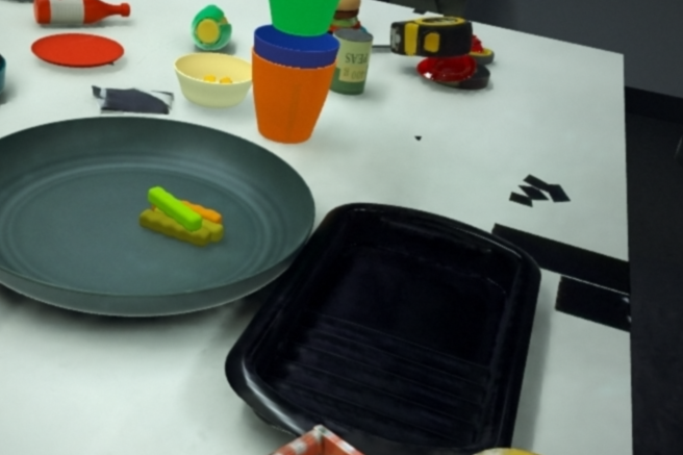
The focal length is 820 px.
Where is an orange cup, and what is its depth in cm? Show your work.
Pixel: (282, 89)
Opposite edges: (253, 91), (324, 102)
Apparent size = sqrt((324 - 253)^2 + (102 - 91)^2) = 72 px
Physical size ≈ 6.6 cm
Depth = focal length * physical size / apparent size = 820 * 6.6 / 72 = 75.2 cm
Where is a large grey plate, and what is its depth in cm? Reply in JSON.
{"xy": [56, 184], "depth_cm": 62.3}
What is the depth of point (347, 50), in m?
0.864
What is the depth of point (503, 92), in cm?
96.1
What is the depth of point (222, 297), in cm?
49.3
